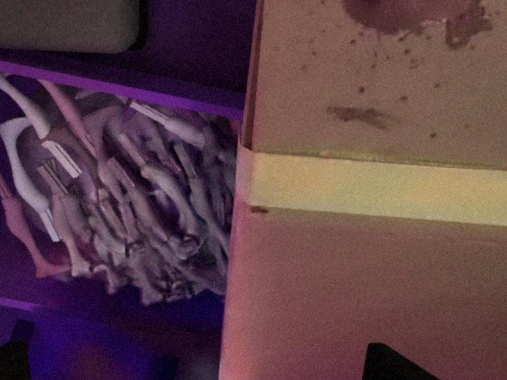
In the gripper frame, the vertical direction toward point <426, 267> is down.
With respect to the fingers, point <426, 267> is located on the right.
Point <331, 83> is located 13.9 cm from the end effector's fingertips.
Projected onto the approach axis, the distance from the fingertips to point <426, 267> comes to 13.1 cm.
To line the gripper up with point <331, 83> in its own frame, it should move 5.3 cm to the right and 2.8 cm up.
